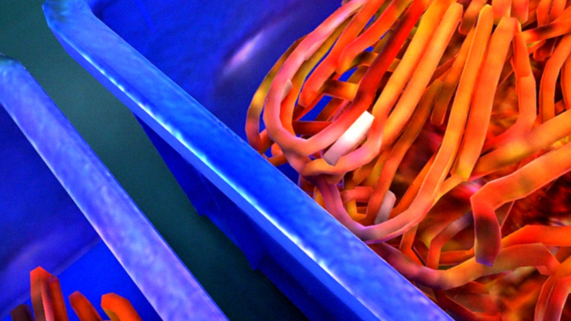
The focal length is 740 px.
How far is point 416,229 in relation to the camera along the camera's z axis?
0.850ft

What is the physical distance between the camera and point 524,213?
28.0cm

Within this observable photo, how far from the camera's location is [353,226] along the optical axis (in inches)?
10.12

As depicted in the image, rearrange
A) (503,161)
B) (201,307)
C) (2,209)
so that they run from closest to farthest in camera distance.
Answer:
(201,307) → (503,161) → (2,209)

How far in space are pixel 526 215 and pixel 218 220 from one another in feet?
0.543

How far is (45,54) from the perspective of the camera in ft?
1.556

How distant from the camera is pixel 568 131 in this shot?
239 millimetres

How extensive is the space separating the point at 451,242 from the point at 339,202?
1.71 inches

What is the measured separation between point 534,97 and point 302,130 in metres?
0.091

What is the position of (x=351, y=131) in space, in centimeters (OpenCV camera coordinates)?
(2.4, -1.0, 26.3)

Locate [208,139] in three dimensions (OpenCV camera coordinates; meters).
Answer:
(-0.026, -0.007, 0.247)

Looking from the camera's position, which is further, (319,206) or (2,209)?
(2,209)

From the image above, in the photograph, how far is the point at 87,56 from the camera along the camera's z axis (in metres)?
0.272

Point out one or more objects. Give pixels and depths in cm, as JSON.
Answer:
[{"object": "orange strands", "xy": [513, 146], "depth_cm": 24.6}]

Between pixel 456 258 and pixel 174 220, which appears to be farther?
pixel 174 220

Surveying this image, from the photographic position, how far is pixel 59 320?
0.286m

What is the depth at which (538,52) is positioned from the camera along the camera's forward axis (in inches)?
11.81

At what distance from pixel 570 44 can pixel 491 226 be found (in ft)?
0.322
